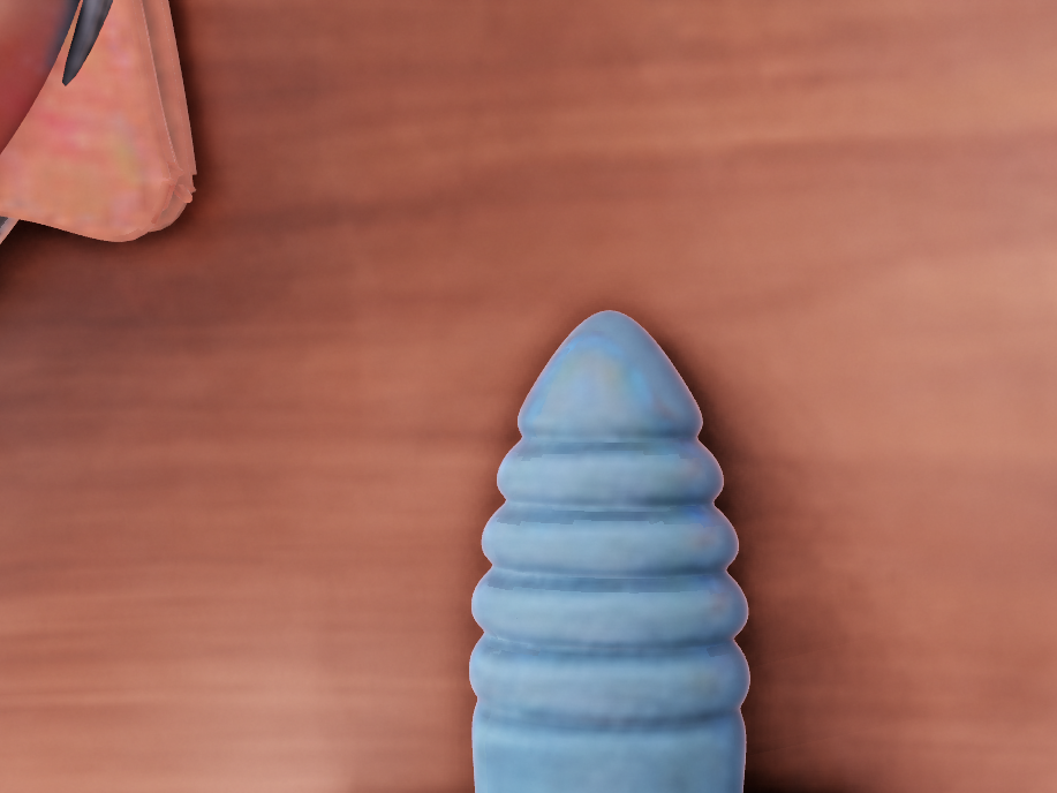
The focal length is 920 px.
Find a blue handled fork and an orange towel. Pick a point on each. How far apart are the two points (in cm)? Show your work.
Blue handled fork: pixel (559, 738), depth ≈ 7.0 cm
Orange towel: pixel (85, 137), depth ≈ 7.7 cm
Difference across the image ≈ 6.2 cm
Depth difference = 7.7 - 7.0 = 0.7 cm
Straight-line distance = sqrt(difference across the image^2 + depth difference^2) = sqrt(6.2^2 + 0.7^2) = 6.2 cm
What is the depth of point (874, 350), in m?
0.085
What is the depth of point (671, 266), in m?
0.085
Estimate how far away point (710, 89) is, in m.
0.084
